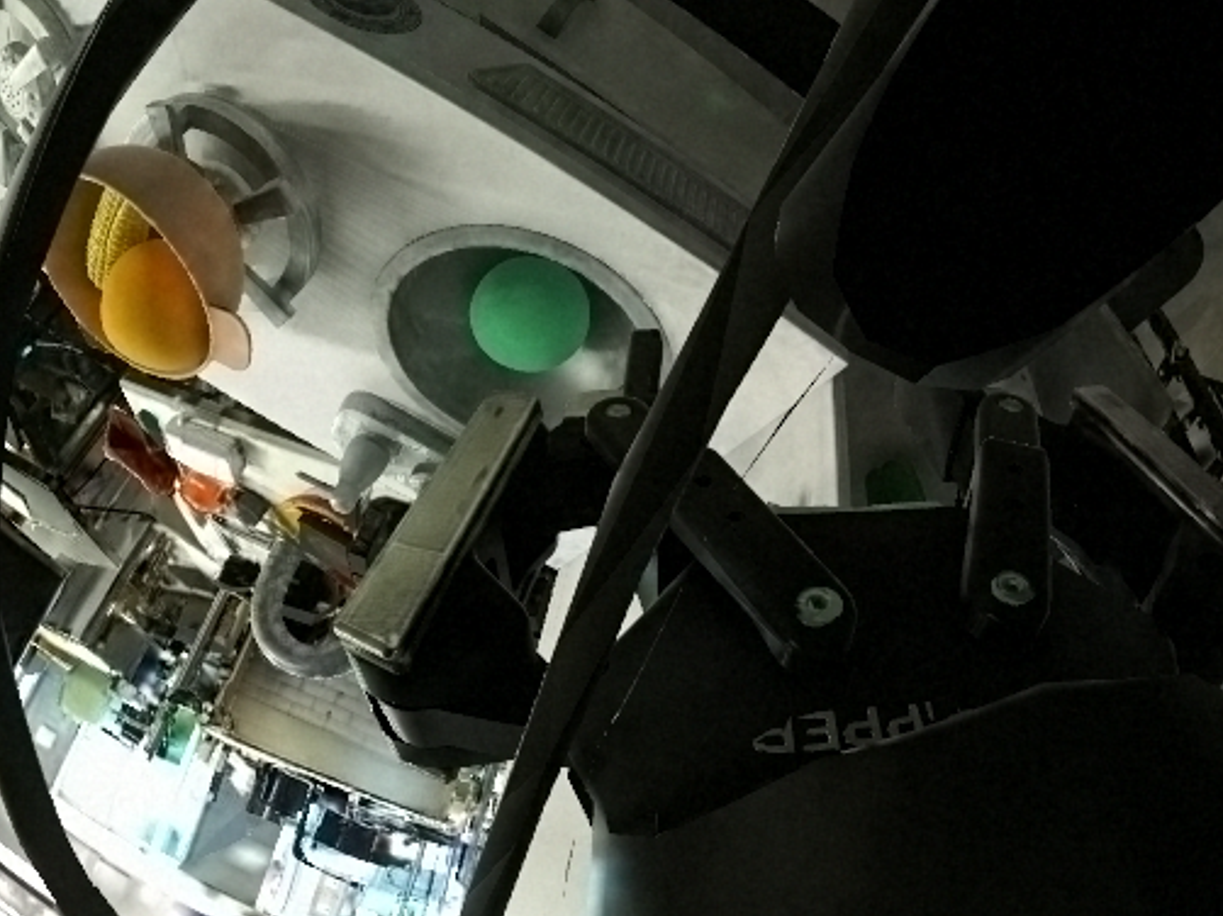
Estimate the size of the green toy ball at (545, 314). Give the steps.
Physical size ≈ 6.2 cm
Endpoints: (470, 314), (589, 314)
Size in the image = 589 − 470 = 119 px
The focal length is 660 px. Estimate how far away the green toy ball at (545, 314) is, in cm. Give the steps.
Distance from the camera = focal length × physical size / size in the image = 660 × 6.2 / 119 = 34.4 cm
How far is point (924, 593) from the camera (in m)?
0.078
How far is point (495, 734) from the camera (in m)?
0.072
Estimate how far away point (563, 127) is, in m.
0.285
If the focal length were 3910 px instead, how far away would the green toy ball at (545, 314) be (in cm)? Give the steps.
Distance from the camera = focal length × physical size / size in the image = 3910 × 6.2 / 119 = 203.7 cm
